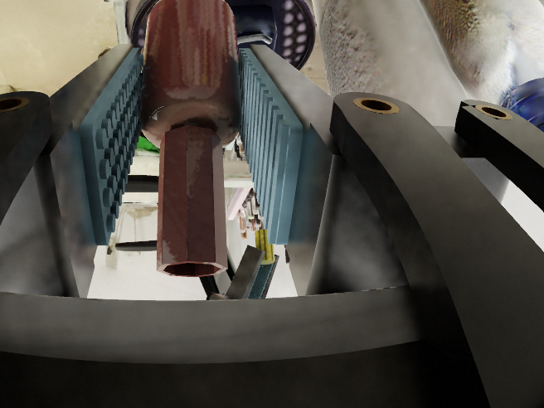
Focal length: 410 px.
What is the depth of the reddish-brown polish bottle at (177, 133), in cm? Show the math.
Physical size ~ 2.6 cm
Edges: (142, 132), (237, 135)
Apparent size = sqrt((237 - 142)**2 + (135 - 132)**2) = 95 px
Distance from the camera = focal length * physical size / apparent size = 410 * 2.6 / 95 = 11.2 cm
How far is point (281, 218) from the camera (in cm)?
6.5
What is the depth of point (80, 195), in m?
0.06
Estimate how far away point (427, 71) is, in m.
0.16
